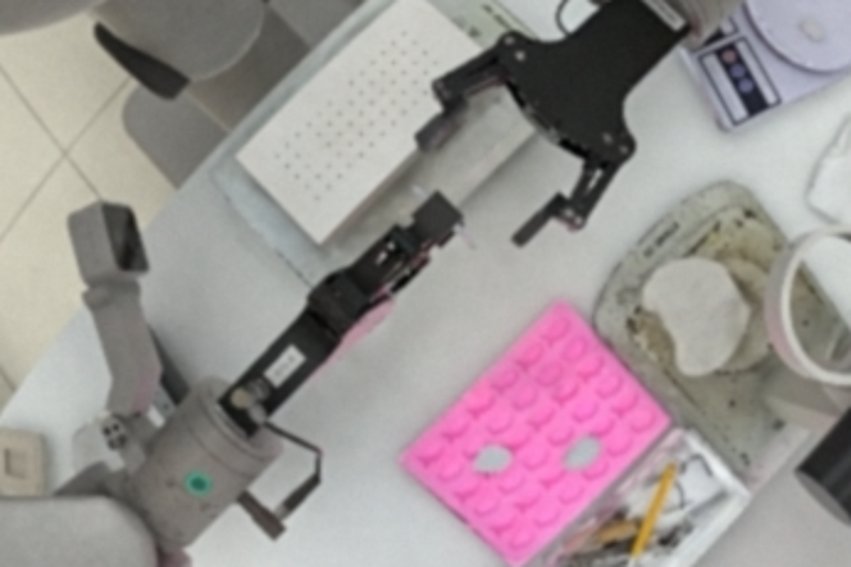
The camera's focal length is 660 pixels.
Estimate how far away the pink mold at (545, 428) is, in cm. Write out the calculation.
Real size ≈ 19.7 cm
Edges: (457, 517), (616, 358)
Apparent size = sqrt((616 - 457)^2 + (517 - 358)^2) = 225 px
Depth = focal length * real size / apparent size = 660 * 19.7 / 225 = 57.8 cm
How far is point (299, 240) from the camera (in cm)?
48.0
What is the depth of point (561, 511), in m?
0.560
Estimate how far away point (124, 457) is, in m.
0.316
